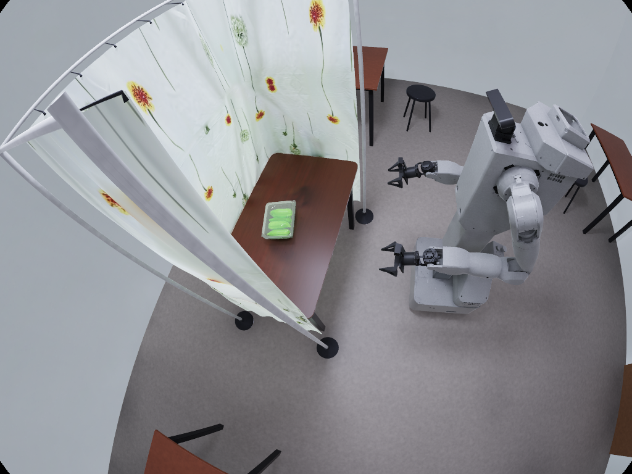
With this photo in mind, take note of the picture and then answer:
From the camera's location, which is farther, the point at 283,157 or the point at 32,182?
the point at 283,157

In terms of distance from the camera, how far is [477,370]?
152.9cm

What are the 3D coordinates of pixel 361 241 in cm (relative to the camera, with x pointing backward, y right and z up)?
(-216.8, 37.7, -3.3)

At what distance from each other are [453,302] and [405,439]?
1.02m

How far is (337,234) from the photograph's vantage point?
4.555ft

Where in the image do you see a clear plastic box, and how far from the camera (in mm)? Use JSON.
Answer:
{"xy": [281, 211], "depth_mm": 1399}

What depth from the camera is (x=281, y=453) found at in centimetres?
146.3

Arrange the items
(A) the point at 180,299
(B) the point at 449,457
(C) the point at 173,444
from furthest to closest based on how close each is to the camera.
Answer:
(A) the point at 180,299 → (B) the point at 449,457 → (C) the point at 173,444

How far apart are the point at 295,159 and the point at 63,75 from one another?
1409 mm

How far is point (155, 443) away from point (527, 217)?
1929mm

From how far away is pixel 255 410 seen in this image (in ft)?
5.39

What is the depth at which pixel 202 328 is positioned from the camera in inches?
78.83

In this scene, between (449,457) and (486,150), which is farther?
(449,457)

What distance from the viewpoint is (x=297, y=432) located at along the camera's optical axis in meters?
1.53

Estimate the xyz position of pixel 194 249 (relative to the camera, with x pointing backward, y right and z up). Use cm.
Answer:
(-32.9, -16.1, -1.6)

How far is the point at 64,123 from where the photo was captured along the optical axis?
12.9 centimetres

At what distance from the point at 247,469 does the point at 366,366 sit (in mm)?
1227

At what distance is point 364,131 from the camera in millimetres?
1445
